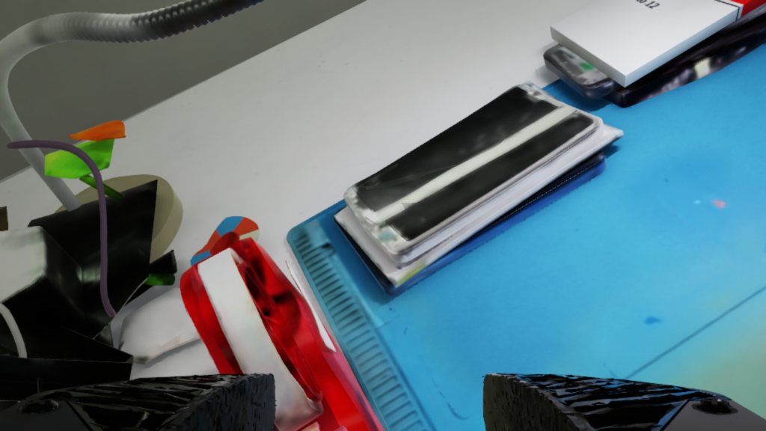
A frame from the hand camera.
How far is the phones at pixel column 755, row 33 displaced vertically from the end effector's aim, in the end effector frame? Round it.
6 inches up
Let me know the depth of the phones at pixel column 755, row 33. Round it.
18 inches
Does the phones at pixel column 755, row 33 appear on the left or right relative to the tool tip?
Right
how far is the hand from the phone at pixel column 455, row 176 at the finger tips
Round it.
12 inches
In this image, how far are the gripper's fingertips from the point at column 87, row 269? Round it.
15 inches
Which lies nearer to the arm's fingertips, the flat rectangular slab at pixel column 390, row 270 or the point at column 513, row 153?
The flat rectangular slab at pixel column 390, row 270
